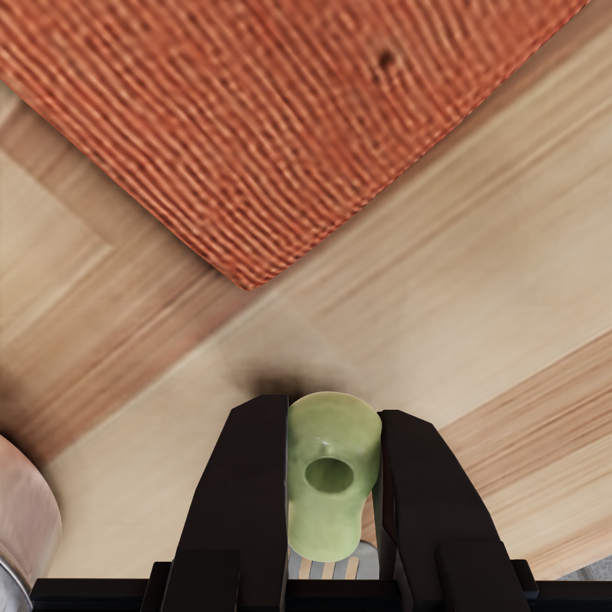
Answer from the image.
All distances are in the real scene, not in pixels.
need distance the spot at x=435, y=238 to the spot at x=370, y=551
3.4 inches
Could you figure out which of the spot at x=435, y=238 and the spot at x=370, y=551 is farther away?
the spot at x=370, y=551
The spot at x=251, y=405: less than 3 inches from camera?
no
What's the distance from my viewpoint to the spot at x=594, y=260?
4.5 inches
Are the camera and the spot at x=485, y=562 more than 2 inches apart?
yes
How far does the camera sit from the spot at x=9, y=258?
4.5 inches
